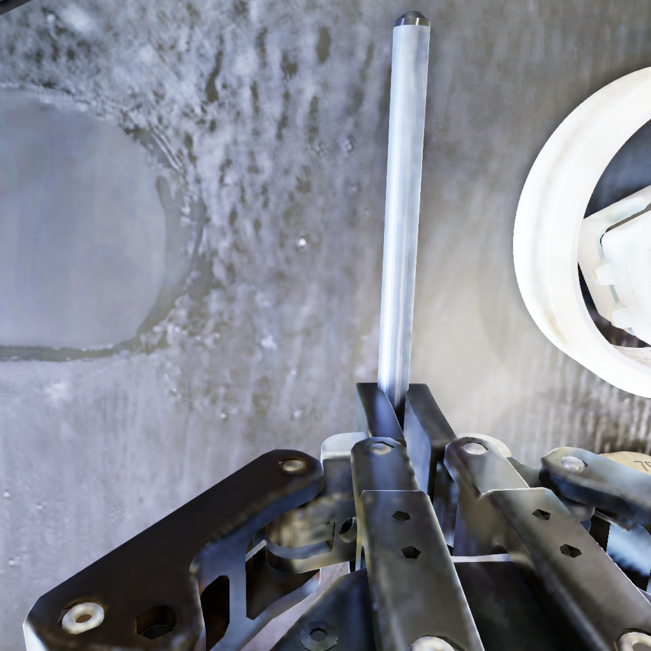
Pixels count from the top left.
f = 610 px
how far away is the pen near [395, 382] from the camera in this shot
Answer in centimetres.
16.0
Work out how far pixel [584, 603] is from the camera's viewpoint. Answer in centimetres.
7.8
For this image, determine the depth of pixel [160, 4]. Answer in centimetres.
15.8
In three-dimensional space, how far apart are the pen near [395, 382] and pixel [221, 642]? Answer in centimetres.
7.8
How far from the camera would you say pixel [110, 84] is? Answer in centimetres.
16.2
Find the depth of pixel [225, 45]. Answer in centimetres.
16.2
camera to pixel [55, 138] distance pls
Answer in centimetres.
16.5
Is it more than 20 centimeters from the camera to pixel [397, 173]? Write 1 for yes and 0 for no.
0
